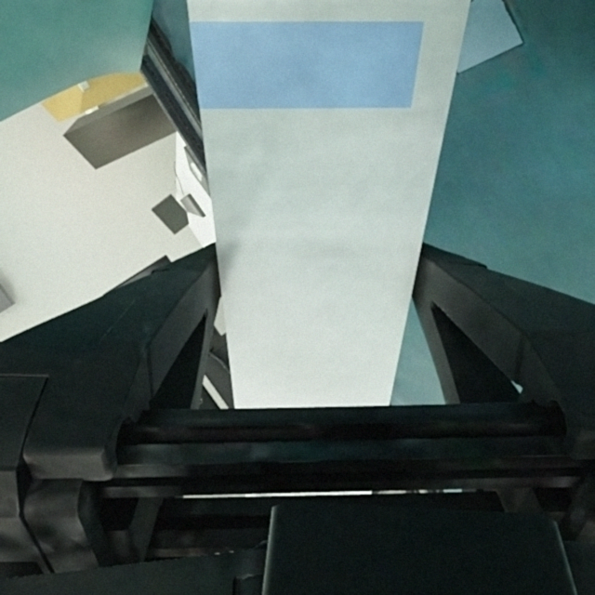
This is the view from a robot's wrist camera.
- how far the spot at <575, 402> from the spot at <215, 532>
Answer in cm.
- 6.7cm
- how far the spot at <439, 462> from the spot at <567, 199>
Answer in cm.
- 15.2cm
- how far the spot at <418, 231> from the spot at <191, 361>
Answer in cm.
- 6.4cm
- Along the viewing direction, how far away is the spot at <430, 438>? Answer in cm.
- 9.0cm
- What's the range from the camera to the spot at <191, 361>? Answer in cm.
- 13.5cm
